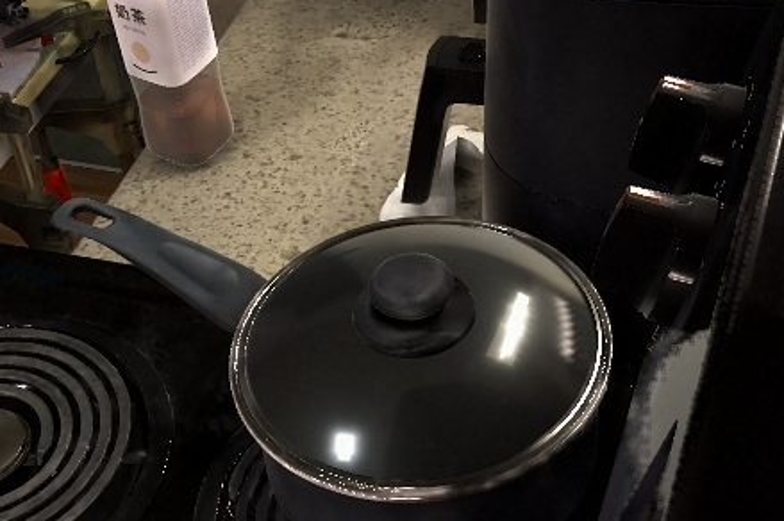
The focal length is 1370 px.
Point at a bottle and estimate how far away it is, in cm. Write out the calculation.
Location: (165, 27)
Edges: (130, 78), (217, 54)
Size in pixels = sqrt((217 - 130)**2 + (78 - 54)**2) = 90 px
Actual size ~ 6.7 cm
Distance = focal length * actual size / size in pixels = 1370 * 6.7 / 90 = 102.0 cm
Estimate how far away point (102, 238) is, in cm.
78.2
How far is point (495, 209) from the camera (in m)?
0.801
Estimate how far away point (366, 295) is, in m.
0.688
